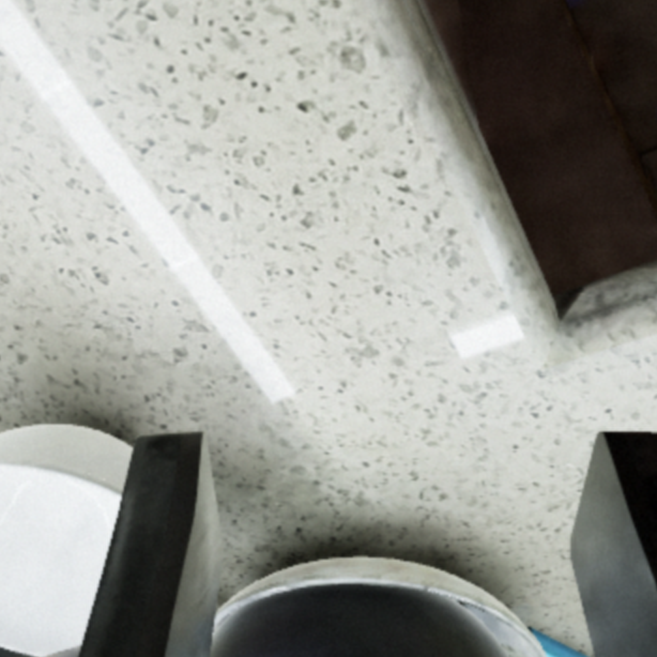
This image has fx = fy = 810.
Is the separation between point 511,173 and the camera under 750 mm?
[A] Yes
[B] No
A

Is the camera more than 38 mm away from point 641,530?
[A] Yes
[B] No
A

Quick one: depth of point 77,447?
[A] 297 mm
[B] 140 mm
A

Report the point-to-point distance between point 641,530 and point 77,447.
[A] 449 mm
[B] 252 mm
B

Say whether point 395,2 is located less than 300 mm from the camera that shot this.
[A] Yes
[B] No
A

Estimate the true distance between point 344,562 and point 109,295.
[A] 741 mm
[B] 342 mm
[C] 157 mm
C

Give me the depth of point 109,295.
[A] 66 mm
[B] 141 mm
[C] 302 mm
C

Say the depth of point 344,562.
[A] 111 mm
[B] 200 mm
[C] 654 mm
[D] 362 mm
D

